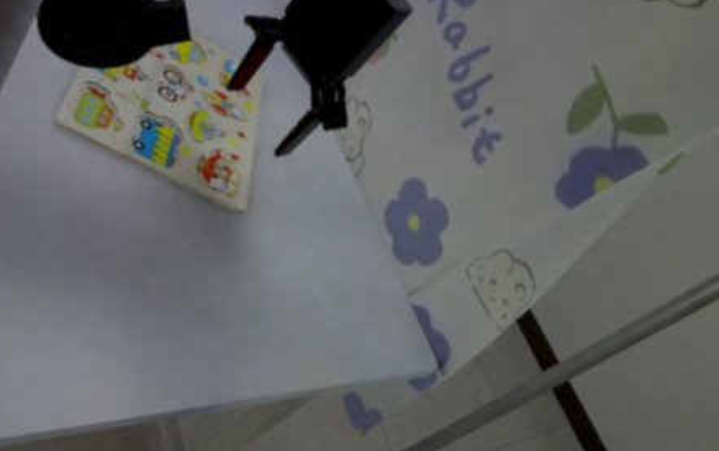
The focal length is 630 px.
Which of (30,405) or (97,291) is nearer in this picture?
(30,405)

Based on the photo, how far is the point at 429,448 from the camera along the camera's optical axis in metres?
0.928

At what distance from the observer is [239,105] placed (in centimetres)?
89.6

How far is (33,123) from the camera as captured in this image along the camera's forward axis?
2.157 ft

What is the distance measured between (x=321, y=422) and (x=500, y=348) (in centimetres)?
98.7

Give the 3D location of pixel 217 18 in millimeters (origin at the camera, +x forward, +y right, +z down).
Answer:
(1004, -224, -324)

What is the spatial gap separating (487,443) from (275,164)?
1.478 metres

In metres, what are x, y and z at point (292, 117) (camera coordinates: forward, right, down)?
(0.979, -0.103, -0.166)

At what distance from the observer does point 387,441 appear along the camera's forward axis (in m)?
1.747

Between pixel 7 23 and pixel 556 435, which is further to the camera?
pixel 556 435

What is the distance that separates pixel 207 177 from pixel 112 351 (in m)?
0.262

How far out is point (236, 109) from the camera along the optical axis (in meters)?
0.883

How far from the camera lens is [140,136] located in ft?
2.424

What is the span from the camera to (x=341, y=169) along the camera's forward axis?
0.982 meters

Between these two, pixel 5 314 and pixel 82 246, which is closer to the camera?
pixel 5 314

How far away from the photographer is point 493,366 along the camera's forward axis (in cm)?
229.7

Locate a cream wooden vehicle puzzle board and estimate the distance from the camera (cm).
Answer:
[120,118], 73.1 cm

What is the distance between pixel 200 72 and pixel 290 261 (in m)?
0.303
